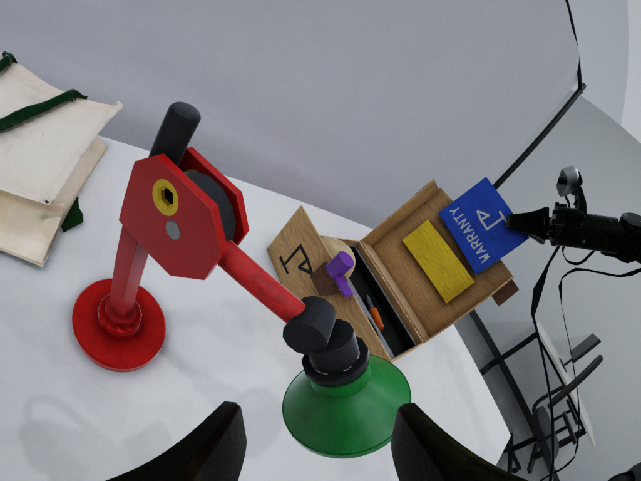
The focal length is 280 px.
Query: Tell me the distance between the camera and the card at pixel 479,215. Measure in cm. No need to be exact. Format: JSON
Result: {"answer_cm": 42}
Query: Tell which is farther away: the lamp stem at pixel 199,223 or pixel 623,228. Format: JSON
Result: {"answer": "pixel 623,228"}
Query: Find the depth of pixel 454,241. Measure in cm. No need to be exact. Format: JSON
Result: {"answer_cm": 46}
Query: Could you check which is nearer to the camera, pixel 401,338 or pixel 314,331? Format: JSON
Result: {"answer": "pixel 314,331"}
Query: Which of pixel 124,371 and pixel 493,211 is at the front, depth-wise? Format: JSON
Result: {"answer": "pixel 124,371"}
